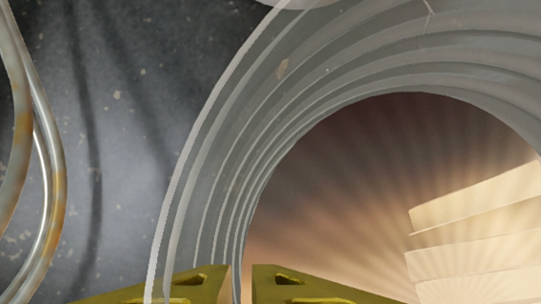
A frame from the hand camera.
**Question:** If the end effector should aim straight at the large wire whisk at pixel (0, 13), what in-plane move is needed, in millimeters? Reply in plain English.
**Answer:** Slide 89 millimeters to the left and 47 millimeters up.

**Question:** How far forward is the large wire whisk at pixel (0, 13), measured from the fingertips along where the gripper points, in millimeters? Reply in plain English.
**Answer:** I'd say 92 millimeters.

